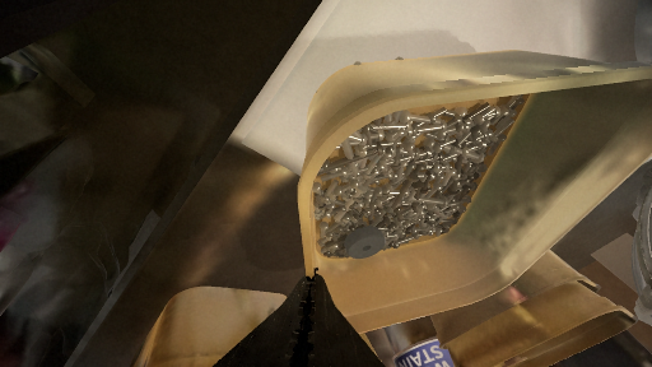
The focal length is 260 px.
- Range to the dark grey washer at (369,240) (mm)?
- 189 mm
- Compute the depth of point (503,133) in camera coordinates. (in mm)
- 165 mm
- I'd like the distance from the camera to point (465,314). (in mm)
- 304 mm
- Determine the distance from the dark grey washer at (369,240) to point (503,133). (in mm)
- 111 mm
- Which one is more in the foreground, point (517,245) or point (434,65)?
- Point (434,65)
